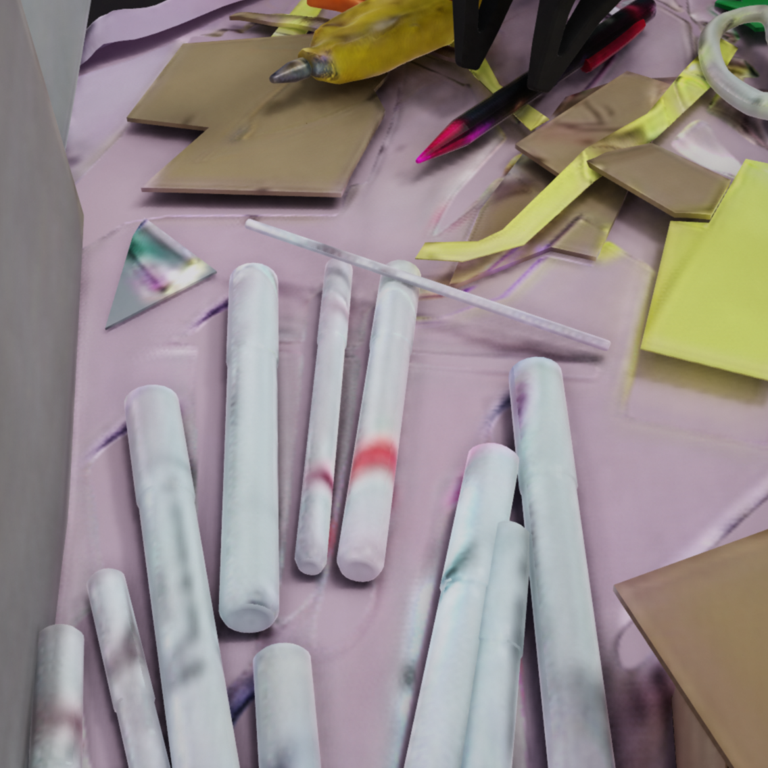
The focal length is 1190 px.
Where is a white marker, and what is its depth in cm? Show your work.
Pixel: (564, 718)
Endpoints: (529, 568), (586, 560)
Span in the image = sqrt((586 - 529)^2 + (568 - 560)^2) = 58 px
Actual span: about 1.5 cm
Depth = focal length * actual span / span in the image = 1190 * 1.5 / 58 = 30.8 cm
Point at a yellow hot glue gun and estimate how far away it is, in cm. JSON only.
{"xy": [393, 5], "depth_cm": 50.6}
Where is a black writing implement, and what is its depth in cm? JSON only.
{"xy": [514, 100], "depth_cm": 47.9}
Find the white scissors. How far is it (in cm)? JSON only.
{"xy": [733, 96], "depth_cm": 47.5}
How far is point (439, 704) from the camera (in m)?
0.290
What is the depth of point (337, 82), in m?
0.493
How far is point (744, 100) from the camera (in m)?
0.471
